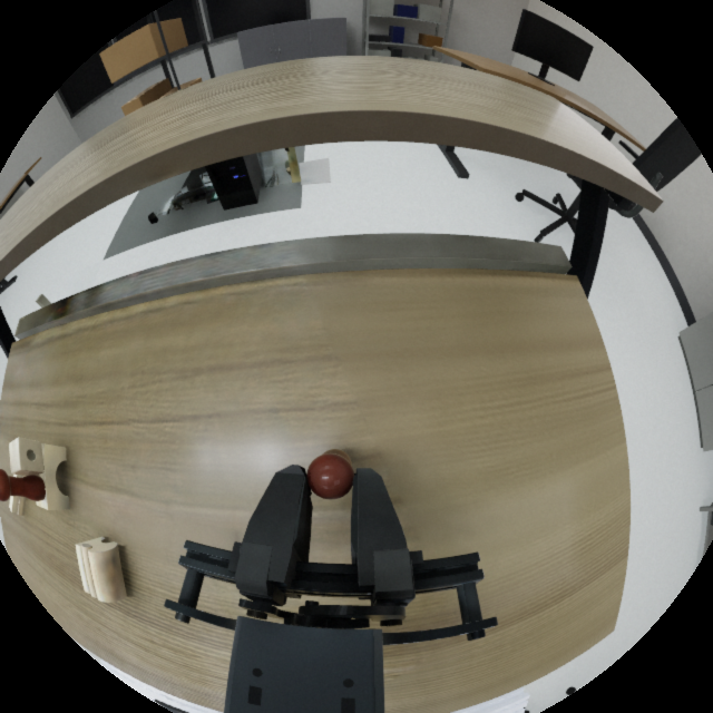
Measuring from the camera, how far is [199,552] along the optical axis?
2.59 inches

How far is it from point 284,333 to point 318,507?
0.391ft

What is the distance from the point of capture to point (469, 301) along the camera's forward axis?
202 millimetres

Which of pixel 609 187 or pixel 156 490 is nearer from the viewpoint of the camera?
pixel 609 187

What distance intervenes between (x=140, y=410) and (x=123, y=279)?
0.508ft

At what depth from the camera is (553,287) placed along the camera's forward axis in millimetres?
211

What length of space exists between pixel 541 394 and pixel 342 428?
0.151 metres

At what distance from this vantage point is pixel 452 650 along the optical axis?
109 millimetres

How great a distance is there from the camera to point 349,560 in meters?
0.140

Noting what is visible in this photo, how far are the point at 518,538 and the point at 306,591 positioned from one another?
0.533ft

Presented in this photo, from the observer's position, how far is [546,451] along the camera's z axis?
6.36 inches

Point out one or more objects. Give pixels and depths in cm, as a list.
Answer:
- grooved light wooden block [111,552]: 11.3 cm

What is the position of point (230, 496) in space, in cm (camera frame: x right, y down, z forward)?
(-8.3, 9.1, 15.2)

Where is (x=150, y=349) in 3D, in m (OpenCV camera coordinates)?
(-0.171, -0.006, 0.186)

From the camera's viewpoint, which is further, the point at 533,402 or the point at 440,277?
the point at 440,277

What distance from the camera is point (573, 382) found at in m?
0.179

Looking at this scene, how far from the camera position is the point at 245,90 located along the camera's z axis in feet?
0.327
